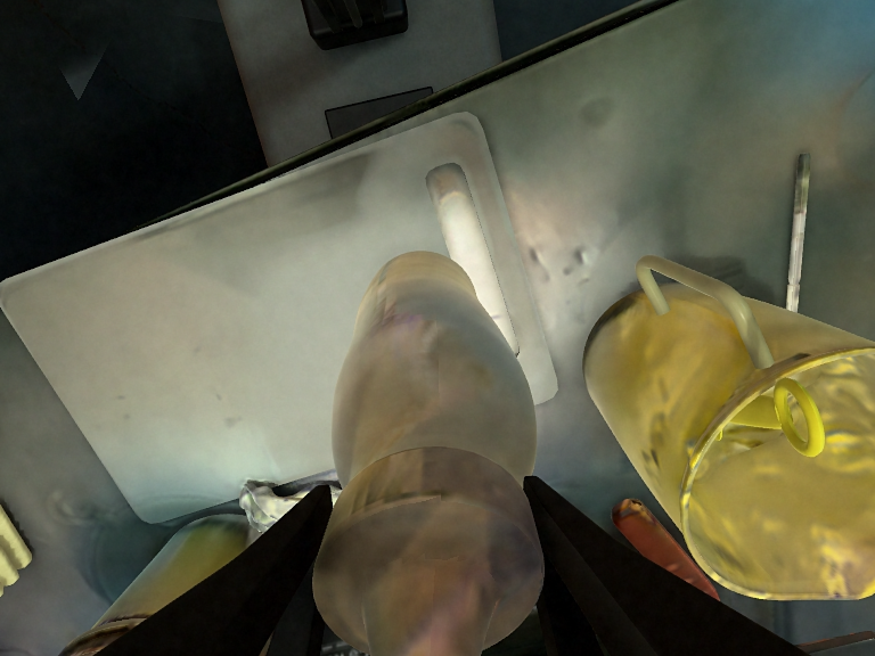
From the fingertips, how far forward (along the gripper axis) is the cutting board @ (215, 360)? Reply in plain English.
Roughly 206 mm ahead of the tips.

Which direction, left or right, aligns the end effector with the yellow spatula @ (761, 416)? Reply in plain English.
I'm going with right.

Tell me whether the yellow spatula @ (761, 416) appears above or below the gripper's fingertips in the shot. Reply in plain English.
In the shot, the yellow spatula @ (761, 416) is above the gripper's fingertips.

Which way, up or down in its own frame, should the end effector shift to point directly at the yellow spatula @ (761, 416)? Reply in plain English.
Shift down.

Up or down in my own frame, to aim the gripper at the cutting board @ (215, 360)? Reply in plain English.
Go down.

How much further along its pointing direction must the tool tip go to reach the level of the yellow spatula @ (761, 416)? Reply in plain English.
About 69 mm, forward only.

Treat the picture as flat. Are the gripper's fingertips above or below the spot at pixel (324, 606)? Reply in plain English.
The gripper's fingertips appear above the spot at pixel (324, 606) in the picture.

